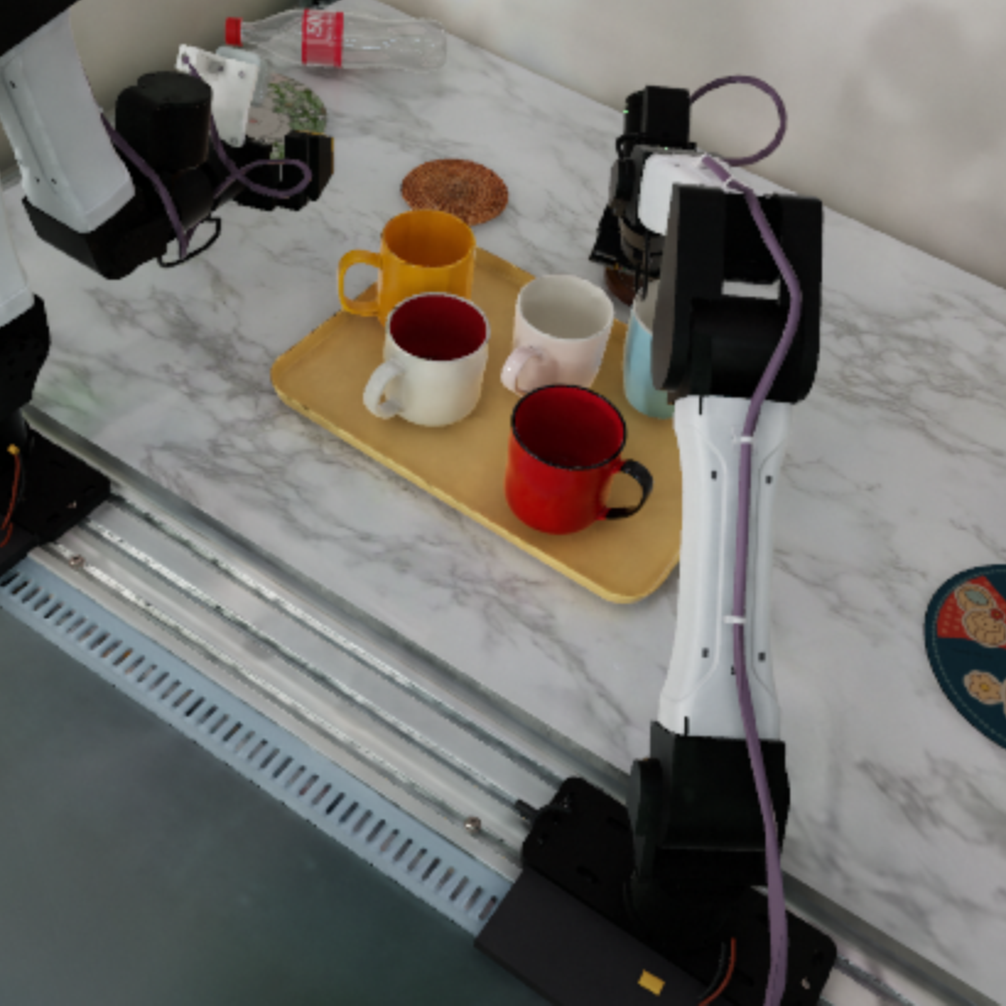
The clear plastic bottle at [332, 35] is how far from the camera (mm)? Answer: 1385 mm.
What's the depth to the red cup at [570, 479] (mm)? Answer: 944 mm.
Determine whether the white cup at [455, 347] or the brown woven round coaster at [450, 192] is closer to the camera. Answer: The white cup.
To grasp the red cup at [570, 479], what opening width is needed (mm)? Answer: 100 mm.
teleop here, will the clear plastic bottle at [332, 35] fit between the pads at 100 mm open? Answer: Yes.
